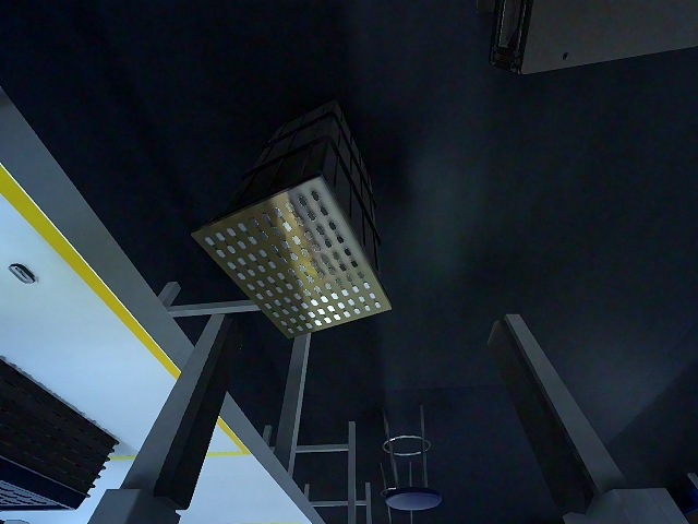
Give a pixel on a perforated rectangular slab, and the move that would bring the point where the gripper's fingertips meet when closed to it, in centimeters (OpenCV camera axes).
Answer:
(275, 260), offset (-12.4, -2.5, 38.9)

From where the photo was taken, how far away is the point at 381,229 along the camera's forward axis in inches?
41.96

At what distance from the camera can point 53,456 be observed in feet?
1.001

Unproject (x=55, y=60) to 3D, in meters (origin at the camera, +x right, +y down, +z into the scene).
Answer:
(-0.738, -0.505, 0.757)

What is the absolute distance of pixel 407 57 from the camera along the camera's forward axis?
2.449ft

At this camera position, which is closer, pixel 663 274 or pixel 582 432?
pixel 582 432

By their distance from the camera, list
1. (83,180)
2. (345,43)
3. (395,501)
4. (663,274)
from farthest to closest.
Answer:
(395,501) → (663,274) → (83,180) → (345,43)

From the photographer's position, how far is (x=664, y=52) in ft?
2.417

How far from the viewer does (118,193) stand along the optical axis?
986mm

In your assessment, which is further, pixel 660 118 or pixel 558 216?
pixel 558 216

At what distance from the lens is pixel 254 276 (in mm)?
509

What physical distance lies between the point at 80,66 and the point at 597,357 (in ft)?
7.605

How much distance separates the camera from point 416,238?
42.83 inches

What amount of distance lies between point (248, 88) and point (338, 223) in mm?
587

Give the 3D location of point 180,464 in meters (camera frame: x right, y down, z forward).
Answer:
(-0.036, 0.043, 0.064)

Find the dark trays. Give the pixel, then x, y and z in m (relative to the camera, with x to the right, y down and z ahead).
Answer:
[76, 440], at (-0.296, 0.194, 0.328)

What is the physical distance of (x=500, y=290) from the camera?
4.100ft

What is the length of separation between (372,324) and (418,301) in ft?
0.801

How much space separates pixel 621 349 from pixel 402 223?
1.374 metres

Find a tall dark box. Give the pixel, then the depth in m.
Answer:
(325, 153), 0.490 m
